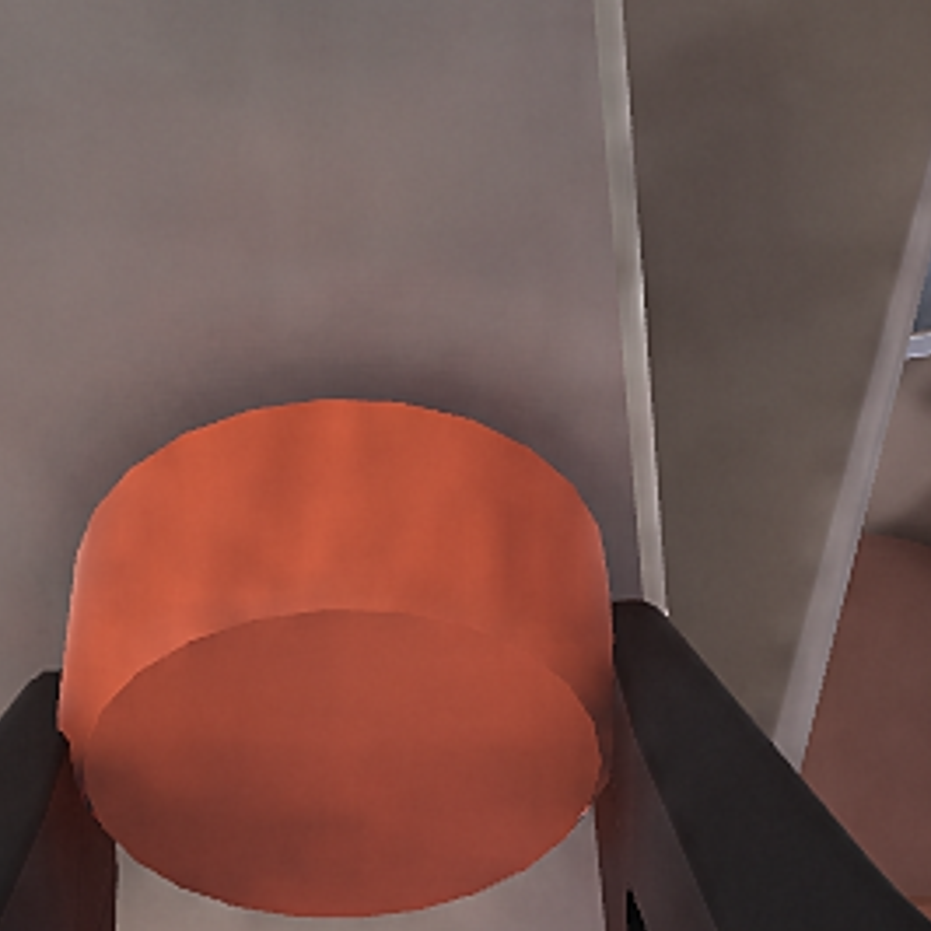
The orange cap at pixel (x=341, y=740) measures twenty-six millimetres across.
Relative to the camera, the orange cap at pixel (x=341, y=740) sits at a depth of one hundred three millimetres.
